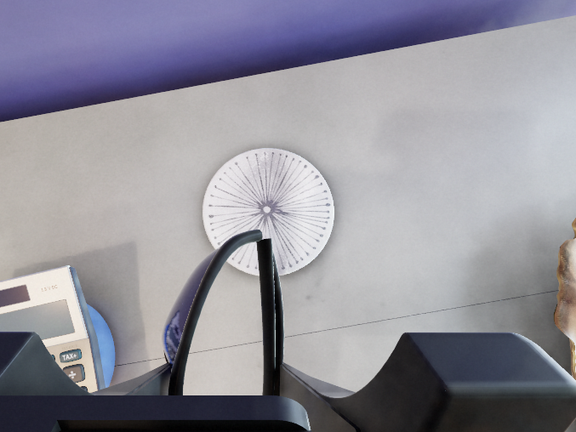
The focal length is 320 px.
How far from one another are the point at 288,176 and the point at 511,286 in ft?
0.613

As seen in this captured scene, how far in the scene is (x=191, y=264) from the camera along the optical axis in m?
0.248

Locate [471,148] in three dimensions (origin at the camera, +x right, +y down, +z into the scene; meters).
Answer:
(0.144, -0.054, 0.300)

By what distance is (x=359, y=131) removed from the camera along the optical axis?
29.1 centimetres

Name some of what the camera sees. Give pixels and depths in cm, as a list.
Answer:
- sunglasses (180, 318): 12.6 cm

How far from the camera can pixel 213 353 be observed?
236mm

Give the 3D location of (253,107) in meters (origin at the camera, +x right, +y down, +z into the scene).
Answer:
(-0.034, -0.093, 0.284)

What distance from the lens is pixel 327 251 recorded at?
26.5cm

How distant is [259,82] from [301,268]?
0.165 meters

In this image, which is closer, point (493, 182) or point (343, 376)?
point (343, 376)

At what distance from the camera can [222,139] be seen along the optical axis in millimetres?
274

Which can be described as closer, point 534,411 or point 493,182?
point 534,411

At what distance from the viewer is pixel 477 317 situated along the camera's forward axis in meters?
0.269

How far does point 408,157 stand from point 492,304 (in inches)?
5.03

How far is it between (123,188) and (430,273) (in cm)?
25.4

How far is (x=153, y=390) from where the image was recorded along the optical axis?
104 millimetres

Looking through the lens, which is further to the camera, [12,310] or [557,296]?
[557,296]

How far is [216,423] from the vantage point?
0.035 meters
